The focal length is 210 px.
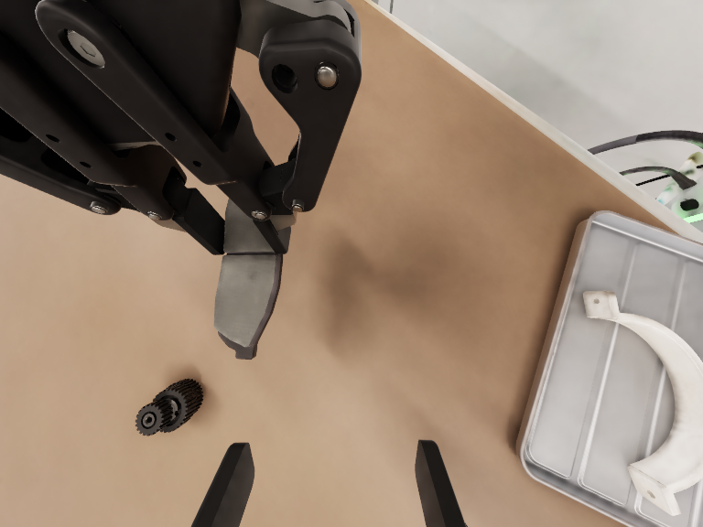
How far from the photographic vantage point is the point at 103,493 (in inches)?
7.19

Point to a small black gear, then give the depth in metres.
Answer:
[158, 409], 0.164 metres

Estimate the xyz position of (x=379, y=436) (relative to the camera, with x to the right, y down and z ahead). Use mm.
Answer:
(24, 150, 183)

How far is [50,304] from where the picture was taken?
0.21m

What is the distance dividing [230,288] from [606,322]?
0.31 m

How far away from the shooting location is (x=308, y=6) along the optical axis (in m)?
0.05

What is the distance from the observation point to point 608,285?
0.20 metres

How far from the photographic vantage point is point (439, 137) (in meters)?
0.23

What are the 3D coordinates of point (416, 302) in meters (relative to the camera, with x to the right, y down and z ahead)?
(0.062, 0.037, 0.202)

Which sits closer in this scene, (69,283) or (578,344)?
(578,344)

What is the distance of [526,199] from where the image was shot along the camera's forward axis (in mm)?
217

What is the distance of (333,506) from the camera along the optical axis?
0.574 ft

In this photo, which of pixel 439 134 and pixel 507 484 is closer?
pixel 507 484

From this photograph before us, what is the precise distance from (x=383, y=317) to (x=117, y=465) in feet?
0.88

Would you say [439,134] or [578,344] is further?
[439,134]

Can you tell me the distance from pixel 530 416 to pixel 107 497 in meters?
0.36

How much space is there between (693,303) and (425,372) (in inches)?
9.76

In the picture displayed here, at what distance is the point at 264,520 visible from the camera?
175 mm
